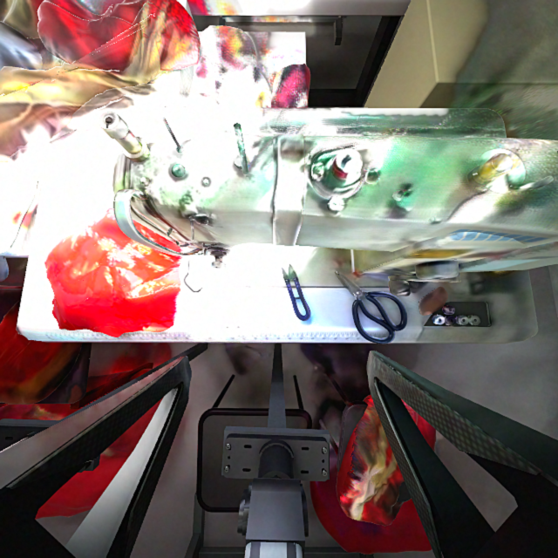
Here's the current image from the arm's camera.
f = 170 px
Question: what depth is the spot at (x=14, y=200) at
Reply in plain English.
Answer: The scene depth at the spot at (x=14, y=200) is 379mm.

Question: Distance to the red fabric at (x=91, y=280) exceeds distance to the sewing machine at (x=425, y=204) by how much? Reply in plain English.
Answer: Compared with the sewing machine at (x=425, y=204), the red fabric at (x=91, y=280) is farther from the lens by 205mm.

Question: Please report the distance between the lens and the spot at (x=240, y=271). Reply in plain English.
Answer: In this image, the depth of the spot at (x=240, y=271) is roughly 393mm.

